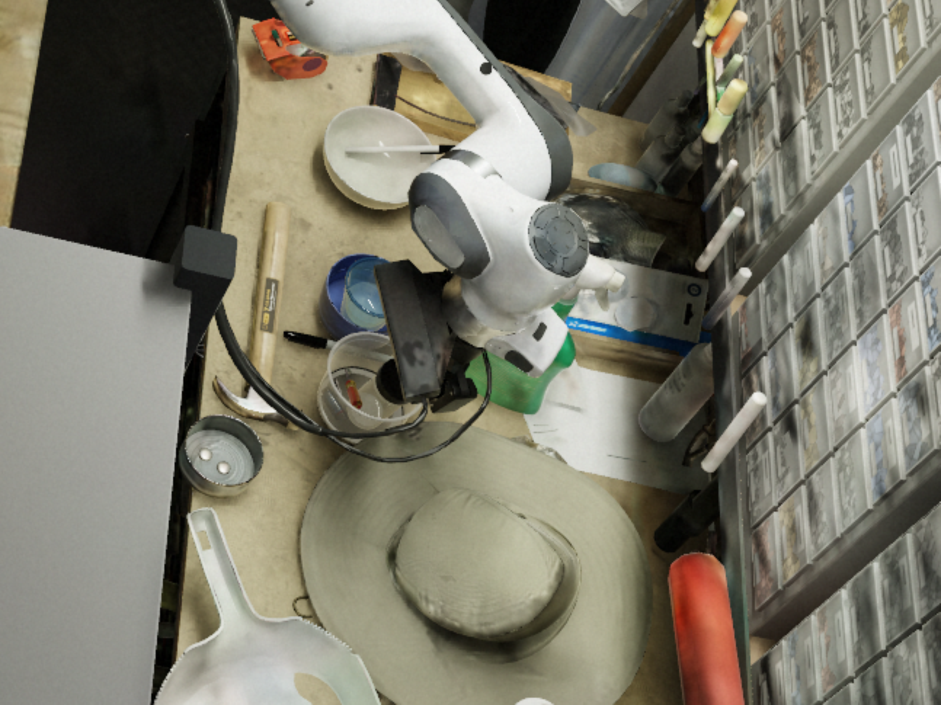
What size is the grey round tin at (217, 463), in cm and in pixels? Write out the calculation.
Physical size: about 9.1 cm
Opposite edges: (202, 494), (239, 420)
Size in the image = sqrt((239 - 202)^2 + (494 - 420)^2) = 83 px
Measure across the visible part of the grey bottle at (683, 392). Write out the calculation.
Physical size: about 5.0 cm
Opposite edges: (667, 379), (700, 407)
Size in the image = sqrt((700 - 667)^2 + (407 - 379)^2) = 43 px
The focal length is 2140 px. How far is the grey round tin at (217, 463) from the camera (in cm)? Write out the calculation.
Distance = focal length * physical size / size in the image = 2140 * 9.1 / 83 = 234.6 cm
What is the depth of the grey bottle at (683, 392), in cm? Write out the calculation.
Distance = focal length * physical size / size in the image = 2140 * 5.0 / 43 = 248.8 cm
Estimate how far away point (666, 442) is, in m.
2.521
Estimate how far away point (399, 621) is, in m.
2.224
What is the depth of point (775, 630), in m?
1.748
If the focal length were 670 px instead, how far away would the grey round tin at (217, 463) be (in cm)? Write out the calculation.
Distance = focal length * physical size / size in the image = 670 * 9.1 / 83 = 73.5 cm
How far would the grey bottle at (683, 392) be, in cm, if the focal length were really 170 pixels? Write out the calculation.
Distance = focal length * physical size / size in the image = 170 * 5.0 / 43 = 19.8 cm
